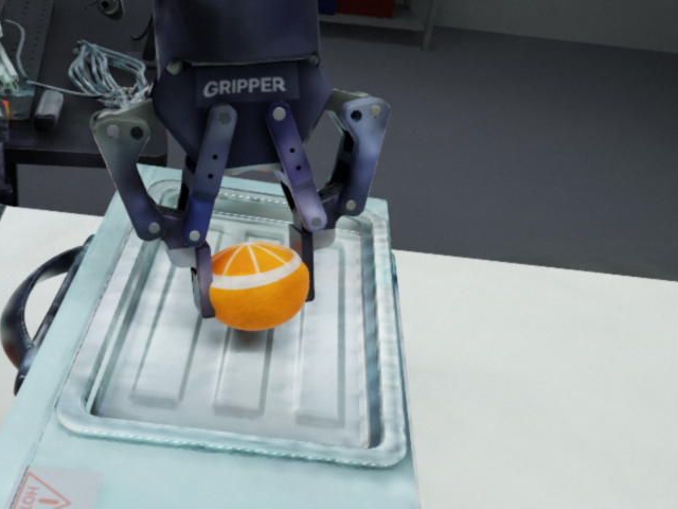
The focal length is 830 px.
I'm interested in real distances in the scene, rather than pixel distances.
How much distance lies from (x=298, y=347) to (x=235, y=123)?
4.95 inches

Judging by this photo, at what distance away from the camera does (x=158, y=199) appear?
0.515m

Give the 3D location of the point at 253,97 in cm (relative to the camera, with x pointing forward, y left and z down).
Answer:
(37.7, 3.9, -7.2)

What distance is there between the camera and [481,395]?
73.5 cm

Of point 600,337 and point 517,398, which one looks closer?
point 517,398

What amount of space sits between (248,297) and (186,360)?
49mm

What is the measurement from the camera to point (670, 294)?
0.941m

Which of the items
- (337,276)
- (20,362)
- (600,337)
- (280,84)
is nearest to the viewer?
(280,84)

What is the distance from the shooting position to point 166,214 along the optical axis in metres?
0.385

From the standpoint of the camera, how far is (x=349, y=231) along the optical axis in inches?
21.39

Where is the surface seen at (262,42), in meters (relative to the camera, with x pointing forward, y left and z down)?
(0.344, 0.032, -0.088)

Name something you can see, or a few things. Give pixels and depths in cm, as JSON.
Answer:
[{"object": "halved orange toy", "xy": [249, 301], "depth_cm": 39.3}]

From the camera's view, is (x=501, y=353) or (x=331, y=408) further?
(x=501, y=353)

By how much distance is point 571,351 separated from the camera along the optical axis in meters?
0.814

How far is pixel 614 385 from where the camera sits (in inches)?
30.68

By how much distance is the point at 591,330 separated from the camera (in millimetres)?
852

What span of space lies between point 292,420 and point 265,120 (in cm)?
14.0

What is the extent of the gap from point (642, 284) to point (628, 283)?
0.057ft
